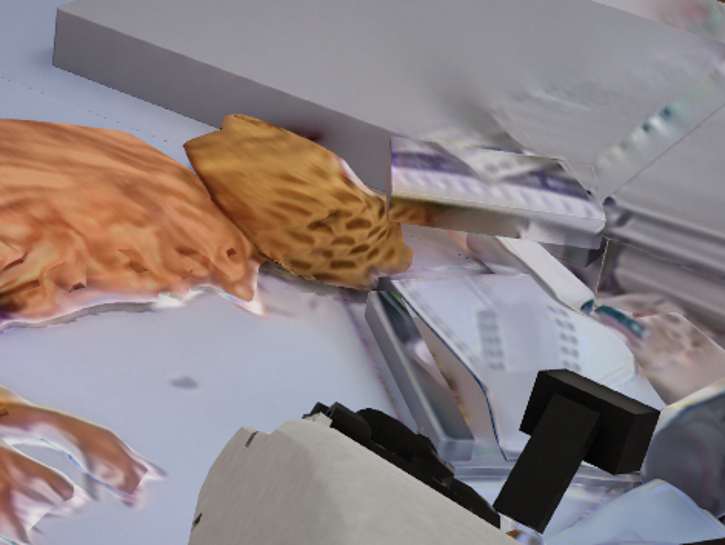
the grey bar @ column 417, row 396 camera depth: 48 in.
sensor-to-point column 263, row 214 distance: 53 in.
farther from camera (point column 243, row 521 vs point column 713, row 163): Point column 713, row 163.
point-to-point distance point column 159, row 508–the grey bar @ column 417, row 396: 8 in.
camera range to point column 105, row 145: 58 in.
